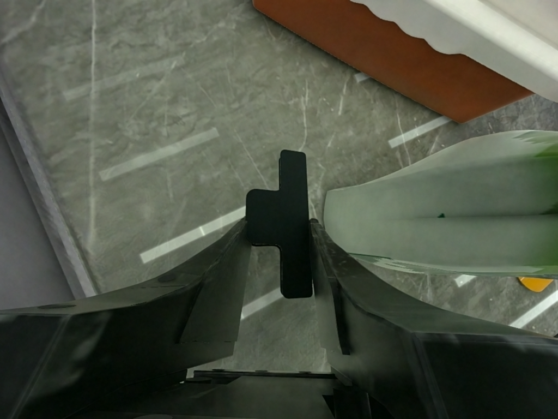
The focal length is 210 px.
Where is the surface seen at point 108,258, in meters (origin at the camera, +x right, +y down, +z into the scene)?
(-0.168, 0.049, 0.207)

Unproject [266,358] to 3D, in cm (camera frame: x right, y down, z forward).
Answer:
(-1.3, 15.4, 21.7)

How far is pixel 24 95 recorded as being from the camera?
21.4 cm

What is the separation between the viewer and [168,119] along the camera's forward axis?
0.230 m

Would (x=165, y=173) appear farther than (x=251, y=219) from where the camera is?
Yes

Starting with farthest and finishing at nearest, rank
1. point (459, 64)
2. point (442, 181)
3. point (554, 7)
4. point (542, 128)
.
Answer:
point (542, 128), point (459, 64), point (554, 7), point (442, 181)

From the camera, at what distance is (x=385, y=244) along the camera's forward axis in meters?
0.159

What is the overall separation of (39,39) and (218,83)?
18.7 cm

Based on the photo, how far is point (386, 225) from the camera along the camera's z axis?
0.163 m

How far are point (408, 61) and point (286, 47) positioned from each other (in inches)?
5.52

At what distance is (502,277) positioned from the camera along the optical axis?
264 mm

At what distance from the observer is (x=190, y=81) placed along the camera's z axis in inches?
9.38

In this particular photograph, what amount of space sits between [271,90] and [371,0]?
120 mm

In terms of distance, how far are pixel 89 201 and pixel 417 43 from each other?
35.7cm

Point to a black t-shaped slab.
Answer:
[270,219]

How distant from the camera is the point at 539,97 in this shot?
30.5cm

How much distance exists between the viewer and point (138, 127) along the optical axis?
0.225 m

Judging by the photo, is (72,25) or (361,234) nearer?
(361,234)
